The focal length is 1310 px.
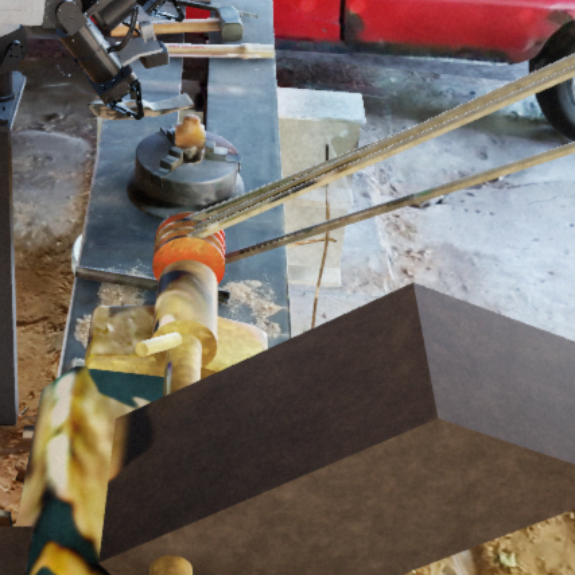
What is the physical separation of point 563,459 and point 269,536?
27.5 centimetres

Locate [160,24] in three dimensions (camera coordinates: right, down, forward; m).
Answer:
(-0.272, -0.564, 2.812)

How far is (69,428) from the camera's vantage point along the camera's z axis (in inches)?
56.53

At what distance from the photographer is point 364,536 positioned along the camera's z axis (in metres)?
1.21

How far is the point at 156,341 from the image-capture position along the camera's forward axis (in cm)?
142.1

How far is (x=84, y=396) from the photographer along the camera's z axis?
147.9cm

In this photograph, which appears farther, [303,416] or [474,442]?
[303,416]

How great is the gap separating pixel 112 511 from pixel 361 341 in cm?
29.0

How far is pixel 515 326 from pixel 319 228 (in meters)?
0.38

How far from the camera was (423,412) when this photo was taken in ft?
3.74

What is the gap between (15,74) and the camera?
8.496ft

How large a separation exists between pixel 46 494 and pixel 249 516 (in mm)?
280

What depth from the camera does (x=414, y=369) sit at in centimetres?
118.9

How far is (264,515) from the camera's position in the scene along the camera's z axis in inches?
46.77

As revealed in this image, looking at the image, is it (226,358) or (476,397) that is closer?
(476,397)

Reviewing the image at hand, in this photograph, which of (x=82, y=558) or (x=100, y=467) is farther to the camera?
(x=100, y=467)

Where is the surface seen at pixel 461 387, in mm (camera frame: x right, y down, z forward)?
(156, 90, 1179)
